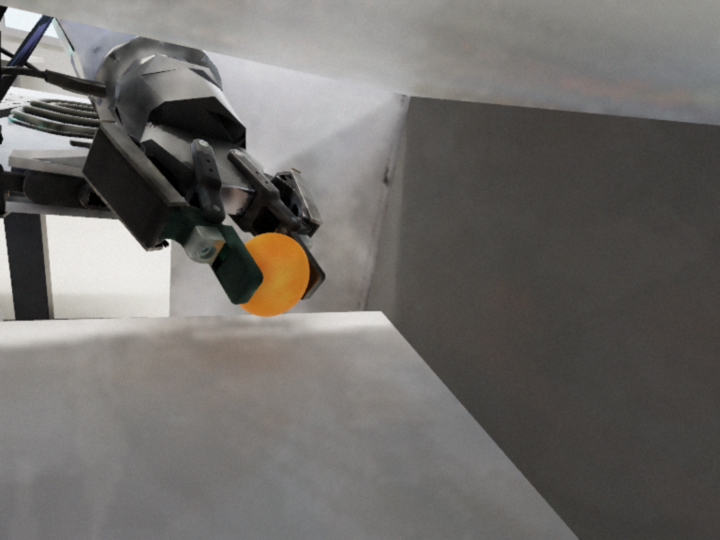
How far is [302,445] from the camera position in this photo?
0.182 m

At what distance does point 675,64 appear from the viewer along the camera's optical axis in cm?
6.3

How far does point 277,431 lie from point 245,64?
309 millimetres

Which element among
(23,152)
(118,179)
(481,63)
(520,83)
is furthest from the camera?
(23,152)

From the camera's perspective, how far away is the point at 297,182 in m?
0.295

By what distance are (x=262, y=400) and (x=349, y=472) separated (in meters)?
0.057

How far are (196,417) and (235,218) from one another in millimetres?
129

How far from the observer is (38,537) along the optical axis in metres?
0.129

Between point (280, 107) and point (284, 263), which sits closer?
point (284, 263)

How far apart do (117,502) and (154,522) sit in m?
0.016

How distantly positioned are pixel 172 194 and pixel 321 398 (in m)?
0.124

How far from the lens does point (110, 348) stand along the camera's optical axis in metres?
0.220

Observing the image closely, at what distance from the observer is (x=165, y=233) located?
204mm

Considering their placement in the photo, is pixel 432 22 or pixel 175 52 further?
pixel 175 52

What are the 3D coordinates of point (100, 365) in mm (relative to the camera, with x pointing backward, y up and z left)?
(-207, -47, 129)

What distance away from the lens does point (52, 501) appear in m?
0.140

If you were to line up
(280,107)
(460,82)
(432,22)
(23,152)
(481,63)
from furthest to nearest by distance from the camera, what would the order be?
(280,107) > (23,152) > (460,82) > (481,63) > (432,22)

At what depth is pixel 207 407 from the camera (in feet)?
0.634

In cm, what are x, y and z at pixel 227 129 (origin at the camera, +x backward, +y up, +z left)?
(-27.9, 9.4, 8.9)

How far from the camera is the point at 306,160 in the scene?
0.348 meters

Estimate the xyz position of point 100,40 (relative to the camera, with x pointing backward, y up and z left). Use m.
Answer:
(-0.249, 0.137, 0.155)

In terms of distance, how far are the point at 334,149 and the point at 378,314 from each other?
13.5cm

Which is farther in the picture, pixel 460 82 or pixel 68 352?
pixel 68 352
